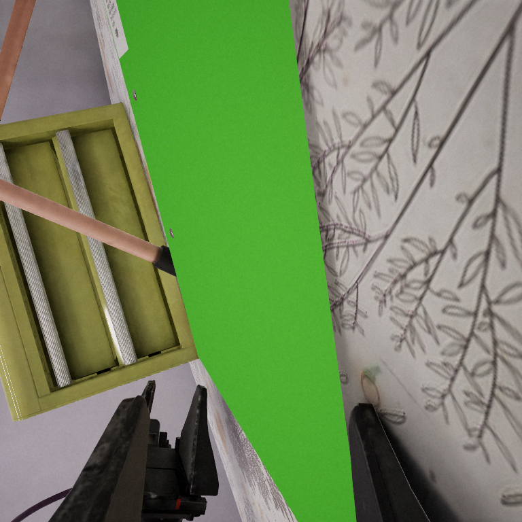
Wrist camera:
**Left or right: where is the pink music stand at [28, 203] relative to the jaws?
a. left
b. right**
a. left

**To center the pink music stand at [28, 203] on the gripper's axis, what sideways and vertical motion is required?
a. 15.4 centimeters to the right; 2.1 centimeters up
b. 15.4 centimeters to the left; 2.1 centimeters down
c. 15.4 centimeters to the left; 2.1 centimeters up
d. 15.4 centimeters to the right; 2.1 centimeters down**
b. 15.4 centimeters to the left; 2.1 centimeters down

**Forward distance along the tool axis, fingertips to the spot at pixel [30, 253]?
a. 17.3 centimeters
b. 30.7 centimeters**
b. 30.7 centimeters

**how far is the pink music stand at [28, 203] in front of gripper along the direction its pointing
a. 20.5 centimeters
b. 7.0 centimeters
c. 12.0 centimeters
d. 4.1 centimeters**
a. 20.5 centimeters

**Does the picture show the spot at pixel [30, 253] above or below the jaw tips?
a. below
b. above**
b. above

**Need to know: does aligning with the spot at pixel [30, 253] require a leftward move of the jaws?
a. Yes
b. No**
a. Yes

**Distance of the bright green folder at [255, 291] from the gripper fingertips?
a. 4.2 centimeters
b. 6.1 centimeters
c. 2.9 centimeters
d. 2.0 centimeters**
b. 6.1 centimeters

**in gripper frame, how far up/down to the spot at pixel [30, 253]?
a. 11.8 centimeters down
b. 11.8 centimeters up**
a. 11.8 centimeters down

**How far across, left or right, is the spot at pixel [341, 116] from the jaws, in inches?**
0.7 inches to the right.

